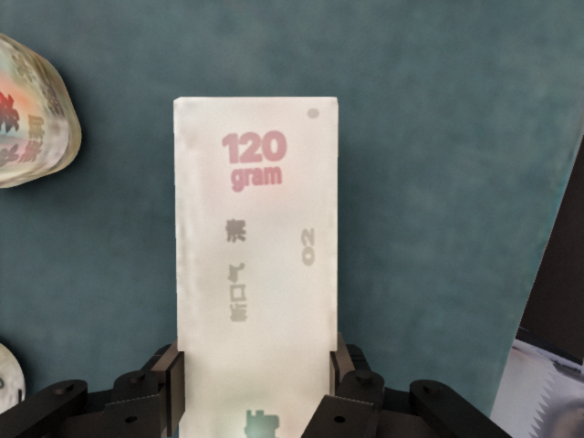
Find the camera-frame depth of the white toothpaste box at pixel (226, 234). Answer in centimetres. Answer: 12.9 centimetres, roughly.
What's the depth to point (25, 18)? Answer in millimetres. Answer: Roughly 184 millimetres from the viewpoint.
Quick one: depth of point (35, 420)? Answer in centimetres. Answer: Approximately 8.9 centimetres.
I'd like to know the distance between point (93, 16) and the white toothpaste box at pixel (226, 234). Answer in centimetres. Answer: It's about 14.4 centimetres.
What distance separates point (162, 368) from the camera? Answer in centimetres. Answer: The depth is 11.8 centimetres.
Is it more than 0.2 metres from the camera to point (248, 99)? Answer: no
